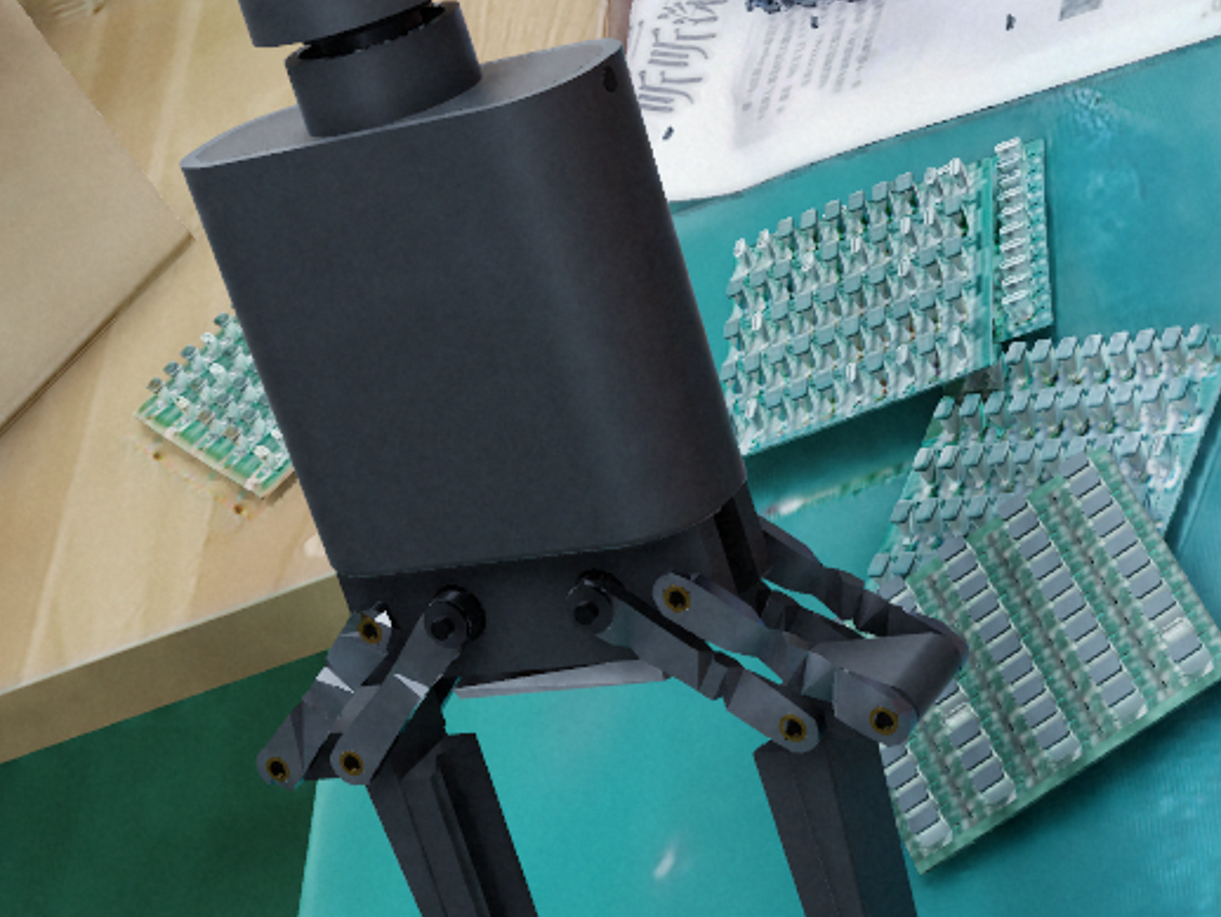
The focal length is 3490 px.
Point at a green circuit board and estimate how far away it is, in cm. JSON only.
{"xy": [922, 267], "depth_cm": 94.9}
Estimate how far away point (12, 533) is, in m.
1.111
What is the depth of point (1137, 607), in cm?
82.2
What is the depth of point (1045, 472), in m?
0.888
